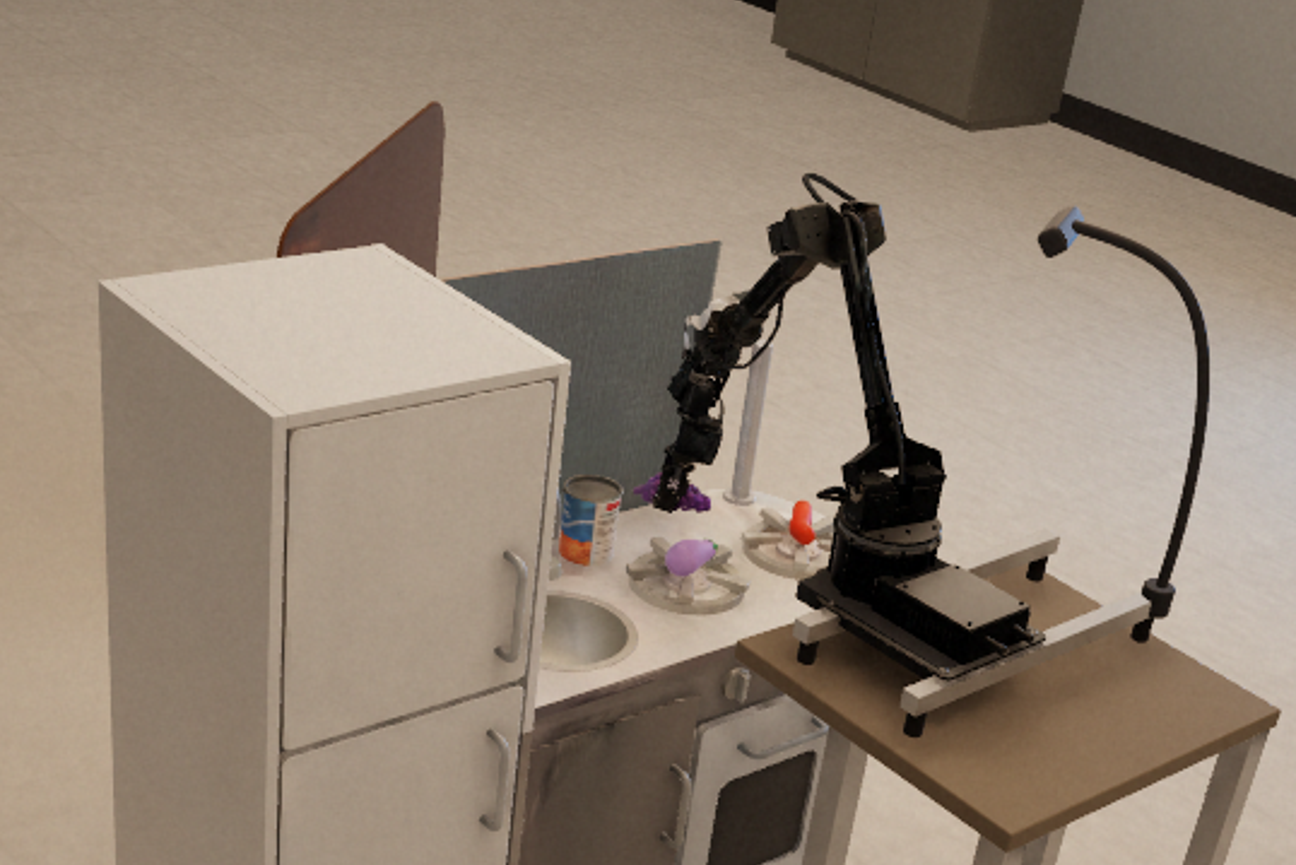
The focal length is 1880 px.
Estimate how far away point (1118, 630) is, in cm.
184.7
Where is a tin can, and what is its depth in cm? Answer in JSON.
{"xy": [598, 531], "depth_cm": 208.6}
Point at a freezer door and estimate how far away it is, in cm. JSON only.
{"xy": [389, 608], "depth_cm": 163.5}
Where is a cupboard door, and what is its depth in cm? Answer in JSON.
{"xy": [634, 781], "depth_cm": 199.0}
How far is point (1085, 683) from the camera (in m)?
1.81
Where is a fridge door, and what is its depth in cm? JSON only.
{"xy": [372, 834], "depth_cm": 175.4}
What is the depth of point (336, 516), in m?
1.55
